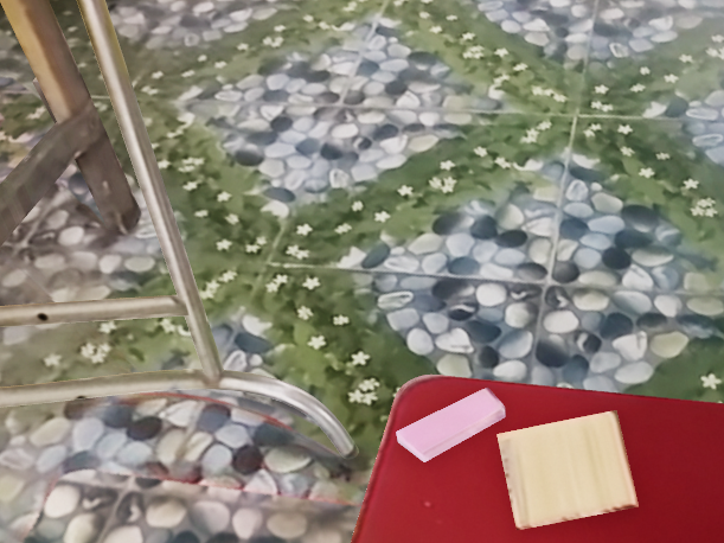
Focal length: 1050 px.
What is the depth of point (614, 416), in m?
0.58
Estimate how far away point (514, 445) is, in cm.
57.8
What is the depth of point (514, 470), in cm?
56.6
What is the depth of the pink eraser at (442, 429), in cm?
59.6
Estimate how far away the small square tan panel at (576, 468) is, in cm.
55.9
